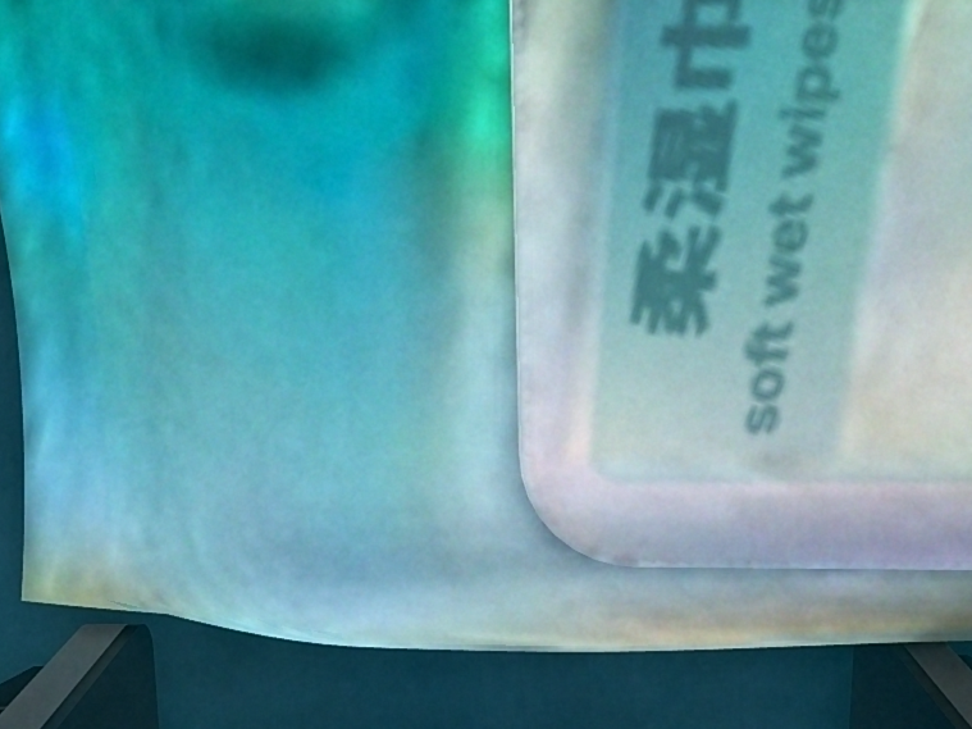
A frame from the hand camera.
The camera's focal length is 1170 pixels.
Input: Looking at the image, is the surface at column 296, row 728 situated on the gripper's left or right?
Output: The surface at column 296, row 728? left.
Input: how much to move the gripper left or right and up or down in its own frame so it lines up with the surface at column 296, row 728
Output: Move the gripper 2.9 centimeters to the left and 1.3 centimeters down.
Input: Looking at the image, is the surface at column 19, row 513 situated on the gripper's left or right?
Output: The surface at column 19, row 513? left.
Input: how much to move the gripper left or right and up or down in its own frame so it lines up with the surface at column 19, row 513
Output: The in-plane displacement from the gripper axis to the surface at column 19, row 513 amounts to 6.5 centimeters to the left and 1.8 centimeters up.
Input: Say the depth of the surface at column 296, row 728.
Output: Roughly 16.4 centimeters.
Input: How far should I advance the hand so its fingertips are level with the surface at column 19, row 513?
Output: 1.3 centimeters along the approach axis.
